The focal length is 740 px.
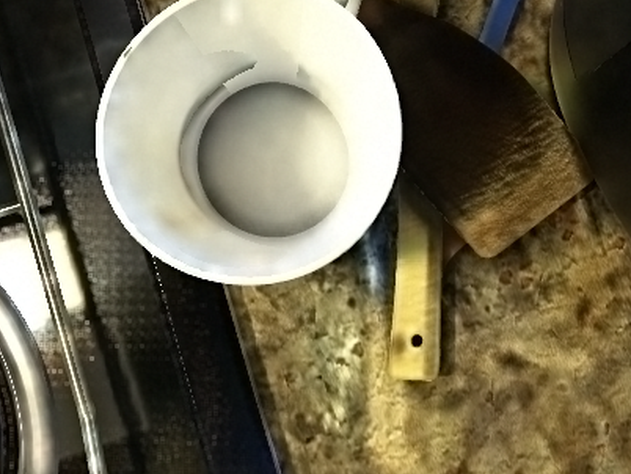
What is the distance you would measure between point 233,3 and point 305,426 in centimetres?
20.5

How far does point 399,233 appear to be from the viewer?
344 mm

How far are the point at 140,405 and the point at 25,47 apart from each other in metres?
0.17

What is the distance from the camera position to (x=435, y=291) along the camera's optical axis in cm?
34.0

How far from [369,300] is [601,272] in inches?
4.54

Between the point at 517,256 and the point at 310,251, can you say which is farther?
the point at 517,256

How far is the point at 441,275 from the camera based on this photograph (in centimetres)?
34.9

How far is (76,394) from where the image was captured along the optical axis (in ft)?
1.05

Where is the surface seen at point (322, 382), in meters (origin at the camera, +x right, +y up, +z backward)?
(0.004, -0.067, -0.355)

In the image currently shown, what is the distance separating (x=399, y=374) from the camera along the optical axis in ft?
1.12

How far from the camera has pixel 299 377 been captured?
1.167 ft

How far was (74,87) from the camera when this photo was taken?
1.135 feet

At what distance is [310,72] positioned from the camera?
288mm

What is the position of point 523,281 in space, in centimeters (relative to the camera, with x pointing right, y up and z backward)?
(10.2, -2.2, -35.4)

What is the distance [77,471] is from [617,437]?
0.807ft
